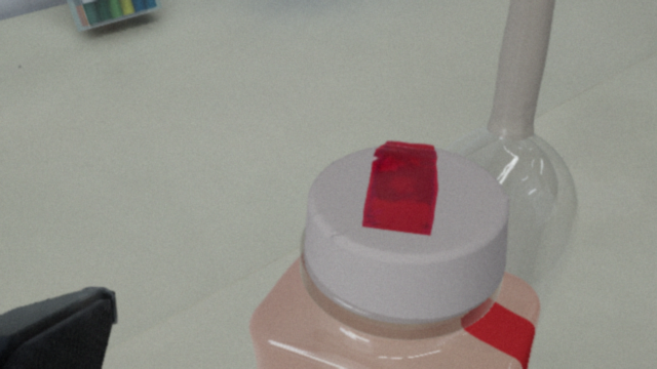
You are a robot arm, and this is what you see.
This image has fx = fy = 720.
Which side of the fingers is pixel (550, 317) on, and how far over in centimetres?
8.6 cm right

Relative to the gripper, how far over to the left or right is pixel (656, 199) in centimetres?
16.8 cm right

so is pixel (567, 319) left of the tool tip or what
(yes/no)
no

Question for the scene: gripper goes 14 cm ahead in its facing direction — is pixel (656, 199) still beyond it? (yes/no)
yes

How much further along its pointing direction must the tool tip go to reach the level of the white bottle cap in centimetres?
1.7 cm

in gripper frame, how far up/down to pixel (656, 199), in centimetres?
11.8 cm down

